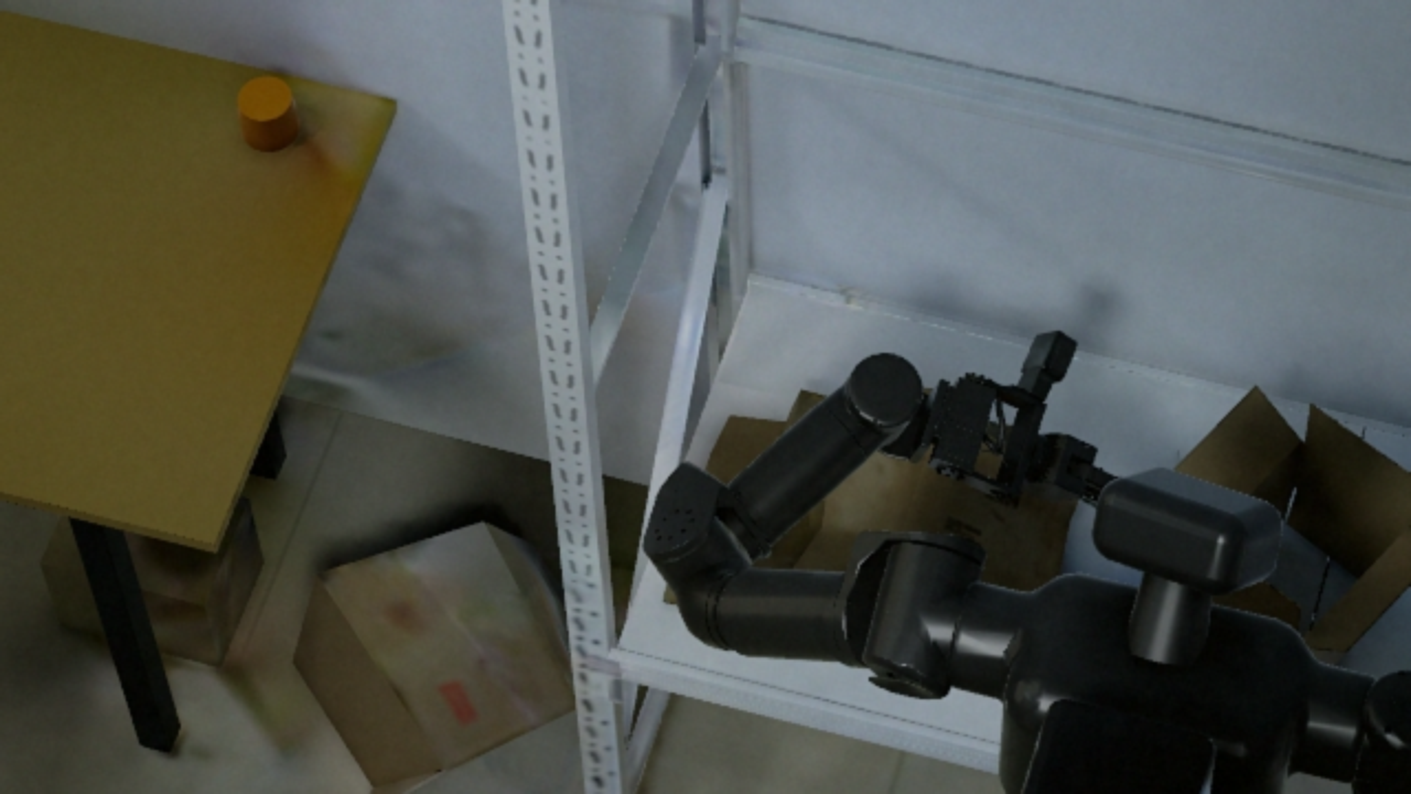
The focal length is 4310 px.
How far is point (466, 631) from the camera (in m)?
4.868
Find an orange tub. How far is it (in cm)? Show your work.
Position in the image: (265, 95)
Edge pixels: (268, 77), (268, 152)
Size in pixels = 152 - 77 = 75 px
Real size ≈ 8.1 cm
Distance from the camera = focal length · real size / size in pixels = 4310 · 8.1 / 75 = 465.5 cm
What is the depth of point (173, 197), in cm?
465.8
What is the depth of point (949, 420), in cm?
424.9
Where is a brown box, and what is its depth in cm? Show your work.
Position in the image: (426, 647)
Edge pixels: (319, 705), (559, 585)
Size in pixels = √((559 - 319)² + (705 - 585)²) = 268 px
Real size ≈ 31.6 cm
Distance from the camera = focal length · real size / size in pixels = 4310 · 31.6 / 268 = 508.2 cm
